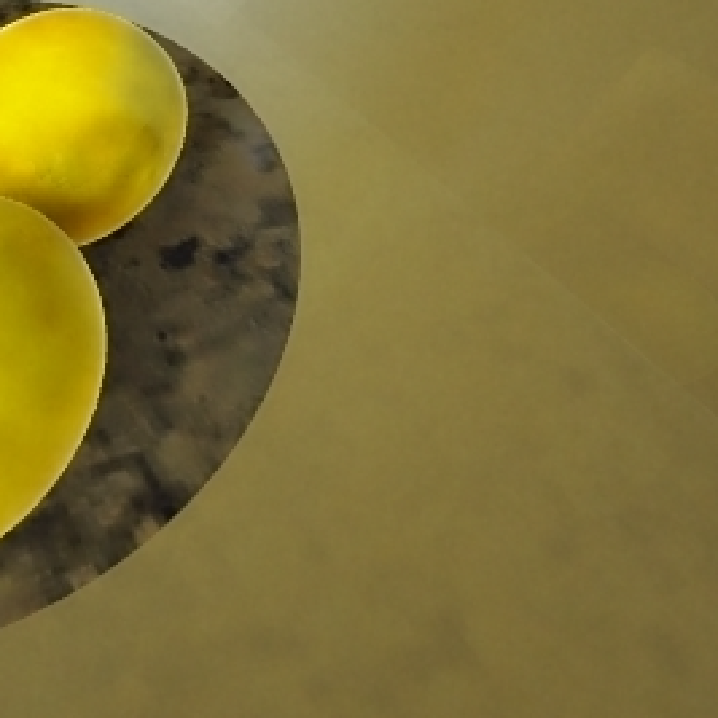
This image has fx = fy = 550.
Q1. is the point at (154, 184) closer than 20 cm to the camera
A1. Yes.

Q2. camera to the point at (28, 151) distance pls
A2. About 8.4 cm.

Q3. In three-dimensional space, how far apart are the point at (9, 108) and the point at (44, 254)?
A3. About 3.7 cm.

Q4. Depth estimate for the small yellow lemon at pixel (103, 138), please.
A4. About 9.1 cm.

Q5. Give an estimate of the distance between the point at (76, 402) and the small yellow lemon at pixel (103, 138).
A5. About 5.2 cm.

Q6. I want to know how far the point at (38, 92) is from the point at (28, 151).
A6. About 1.2 cm.

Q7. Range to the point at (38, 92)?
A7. About 8.3 cm.

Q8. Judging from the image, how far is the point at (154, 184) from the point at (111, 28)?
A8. About 3.6 cm.

